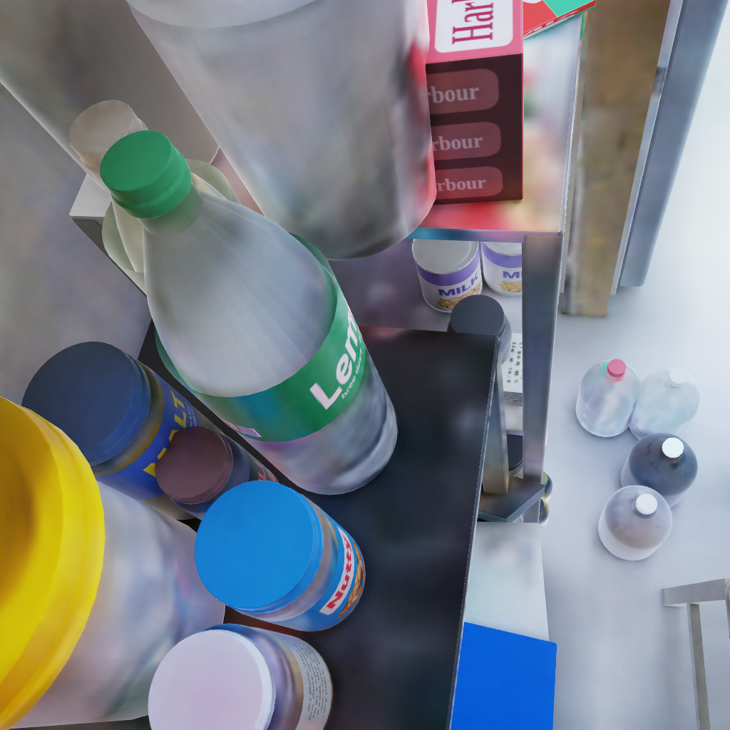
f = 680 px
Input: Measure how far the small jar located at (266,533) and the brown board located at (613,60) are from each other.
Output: About 1151 mm
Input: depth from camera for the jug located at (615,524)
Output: About 1495 mm
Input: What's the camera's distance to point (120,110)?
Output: About 321 mm
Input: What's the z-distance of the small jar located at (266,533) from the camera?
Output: About 373 mm
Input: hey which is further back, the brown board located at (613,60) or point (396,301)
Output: The brown board located at (613,60)
